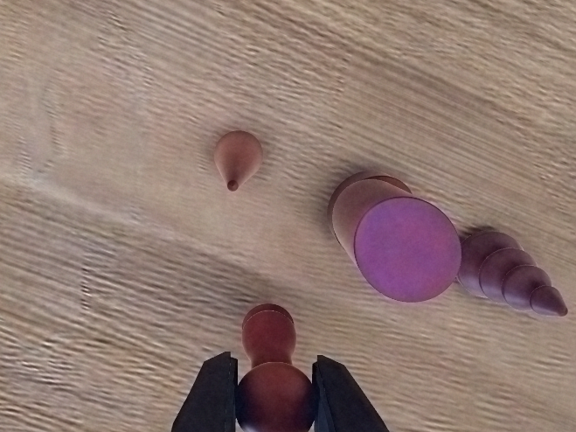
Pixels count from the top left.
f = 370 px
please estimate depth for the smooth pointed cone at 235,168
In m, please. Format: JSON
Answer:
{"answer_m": 0.124}
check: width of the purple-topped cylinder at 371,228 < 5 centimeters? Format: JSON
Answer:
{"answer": true}
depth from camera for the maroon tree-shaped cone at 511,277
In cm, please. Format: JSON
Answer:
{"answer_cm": 16.0}
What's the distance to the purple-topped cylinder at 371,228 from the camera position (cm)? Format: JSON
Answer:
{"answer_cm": 13.5}
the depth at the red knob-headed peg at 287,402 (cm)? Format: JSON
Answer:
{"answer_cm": 12.0}
